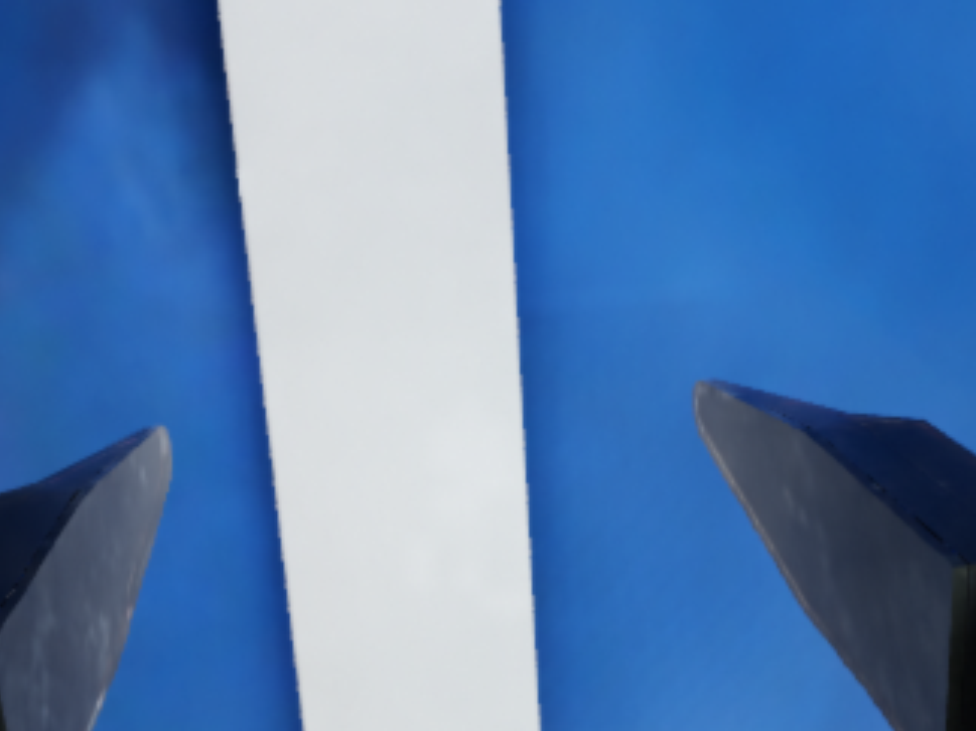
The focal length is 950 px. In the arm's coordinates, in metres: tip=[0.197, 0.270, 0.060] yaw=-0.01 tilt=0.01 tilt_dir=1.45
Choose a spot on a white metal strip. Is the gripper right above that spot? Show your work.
White metal strip: pixel (397, 264)
Where the gripper would land: (417, 342)
Error right in the image: about -0.002 m
Error up in the image: about 0.014 m
Image right, in the arm's axes = (cos(yaw), sin(yaw)) = (cos(-0.01), sin(-0.01)) = (1.000, -0.010)
Image up, in the arm's axes = (-sin(yaw), cos(yaw)) = (0.010, 1.000)
Move = error right * image right + error up * image up = -0.002 * (1.000, -0.010) + 0.014 * (0.010, 1.000) = (-0.002, 0.014) m
New position = tip + move = (0.197, 0.270) + (-0.002, 0.014) = (0.195, 0.284) m
Distance to move = sqrt((-0.002)^2 + 0.014^2) = 0.014 m
Lined up (within 0.02 m)? 0.014 < 0.02, so yes
